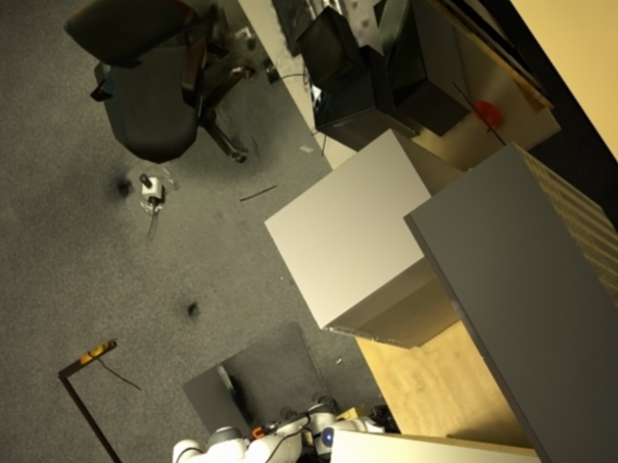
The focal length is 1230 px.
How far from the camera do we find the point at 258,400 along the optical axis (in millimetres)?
5297

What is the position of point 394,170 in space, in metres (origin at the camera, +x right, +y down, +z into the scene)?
(0.240, -0.170, 3.435)

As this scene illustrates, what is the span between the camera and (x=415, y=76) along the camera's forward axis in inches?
155.38

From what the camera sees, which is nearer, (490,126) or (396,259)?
(396,259)

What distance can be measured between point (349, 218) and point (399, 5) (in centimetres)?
90.9

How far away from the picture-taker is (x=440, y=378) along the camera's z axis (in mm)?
3986

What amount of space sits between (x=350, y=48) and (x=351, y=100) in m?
0.17

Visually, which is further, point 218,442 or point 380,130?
point 380,130

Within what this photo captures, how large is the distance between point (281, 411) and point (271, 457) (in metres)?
1.46

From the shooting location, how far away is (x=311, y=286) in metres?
3.50

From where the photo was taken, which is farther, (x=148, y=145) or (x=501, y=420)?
(x=148, y=145)

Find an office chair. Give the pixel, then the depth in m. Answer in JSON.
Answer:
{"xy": [156, 113], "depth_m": 5.296}

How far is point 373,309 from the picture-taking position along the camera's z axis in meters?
3.52

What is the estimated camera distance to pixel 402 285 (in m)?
3.46

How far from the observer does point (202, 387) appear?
17.854 ft

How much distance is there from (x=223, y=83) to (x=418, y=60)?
1.73 metres

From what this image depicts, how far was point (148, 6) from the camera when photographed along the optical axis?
4.97 meters

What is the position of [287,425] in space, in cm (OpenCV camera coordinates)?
(-6.9, 62.6, 394.8)

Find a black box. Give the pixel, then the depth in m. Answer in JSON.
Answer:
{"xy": [335, 47], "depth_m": 3.964}
